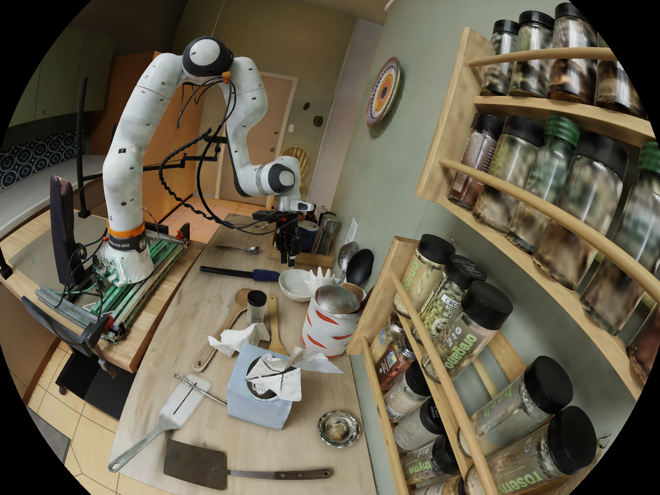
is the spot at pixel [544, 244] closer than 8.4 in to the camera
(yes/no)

Yes

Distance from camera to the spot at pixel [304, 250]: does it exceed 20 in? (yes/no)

Yes

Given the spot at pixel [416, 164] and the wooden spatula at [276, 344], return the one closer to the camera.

The spot at pixel [416, 164]

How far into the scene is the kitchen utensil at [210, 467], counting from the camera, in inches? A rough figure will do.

10 in

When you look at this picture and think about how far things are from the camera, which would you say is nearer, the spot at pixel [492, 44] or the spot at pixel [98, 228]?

The spot at pixel [492, 44]

